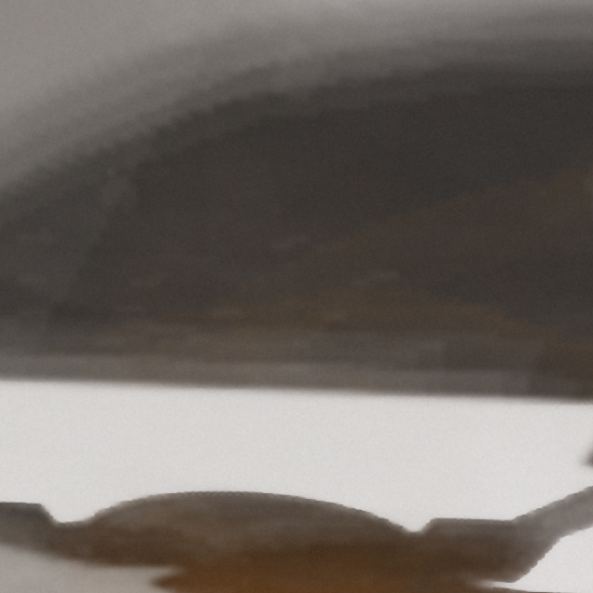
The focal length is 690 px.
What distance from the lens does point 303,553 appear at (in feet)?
0.266

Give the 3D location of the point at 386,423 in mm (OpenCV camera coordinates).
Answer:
(7, 10, 55)

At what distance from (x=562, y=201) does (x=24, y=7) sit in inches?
1.04

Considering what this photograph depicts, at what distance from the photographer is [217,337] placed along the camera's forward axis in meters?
0.045

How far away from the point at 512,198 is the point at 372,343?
15mm

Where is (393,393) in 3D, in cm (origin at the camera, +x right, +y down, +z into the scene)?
(0.7, 0.7, 5.1)

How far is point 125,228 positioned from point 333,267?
0.039 feet

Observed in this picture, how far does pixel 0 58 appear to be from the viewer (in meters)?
0.029

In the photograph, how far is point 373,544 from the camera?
7.8cm

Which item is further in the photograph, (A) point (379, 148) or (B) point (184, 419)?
(B) point (184, 419)

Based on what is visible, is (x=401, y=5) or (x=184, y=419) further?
(x=184, y=419)

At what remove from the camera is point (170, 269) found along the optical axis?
0.131 feet

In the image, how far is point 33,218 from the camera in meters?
0.037

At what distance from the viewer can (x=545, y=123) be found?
3.1 cm

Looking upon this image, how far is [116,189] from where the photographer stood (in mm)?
35

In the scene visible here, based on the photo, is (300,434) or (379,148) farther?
(300,434)

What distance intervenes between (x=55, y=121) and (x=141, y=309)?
0.048 ft

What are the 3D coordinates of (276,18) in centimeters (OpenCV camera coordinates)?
(-0.1, -1.1, 2.7)

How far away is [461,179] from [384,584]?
0.233 feet

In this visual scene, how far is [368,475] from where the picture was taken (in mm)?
63
